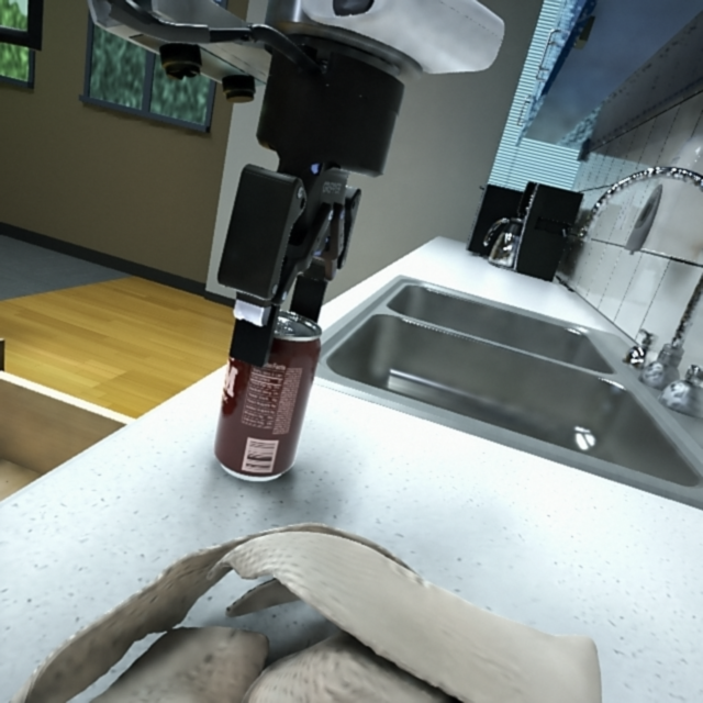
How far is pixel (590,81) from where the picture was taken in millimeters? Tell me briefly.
1486 mm or so.
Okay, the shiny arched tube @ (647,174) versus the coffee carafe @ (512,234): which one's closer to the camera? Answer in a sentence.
The shiny arched tube is the nearer one.
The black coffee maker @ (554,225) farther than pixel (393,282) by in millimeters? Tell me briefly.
Something like 874 mm.
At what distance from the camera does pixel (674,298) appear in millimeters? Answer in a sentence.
The camera is 1059 mm from pixel (674,298).
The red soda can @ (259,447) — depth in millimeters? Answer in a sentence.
Its depth is about 323 mm.
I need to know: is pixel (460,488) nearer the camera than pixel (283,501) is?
Nope.
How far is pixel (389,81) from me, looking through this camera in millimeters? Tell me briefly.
258 mm from the camera.
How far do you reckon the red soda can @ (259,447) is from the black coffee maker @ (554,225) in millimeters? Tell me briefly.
Somewhere around 1997 mm.
